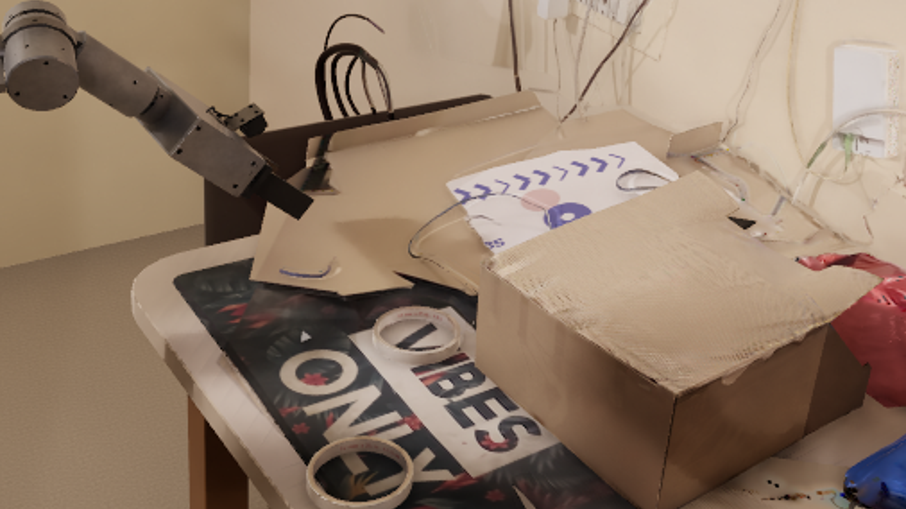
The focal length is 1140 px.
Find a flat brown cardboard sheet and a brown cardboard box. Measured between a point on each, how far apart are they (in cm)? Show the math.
Flat brown cardboard sheet: pixel (362, 185), depth ≈ 138.2 cm
Brown cardboard box: pixel (566, 316), depth ≈ 97.4 cm
Offset in the image plane ≈ 27.8 cm
Depth offset = 138.2 − 97.4 = 40.8 cm
Straight-line distance = √(offset in the image plane² + depth offset²) = √(27.8² + 40.8²) = 49.4 cm
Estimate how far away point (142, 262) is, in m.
2.545
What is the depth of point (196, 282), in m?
1.166
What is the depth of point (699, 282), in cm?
102.2
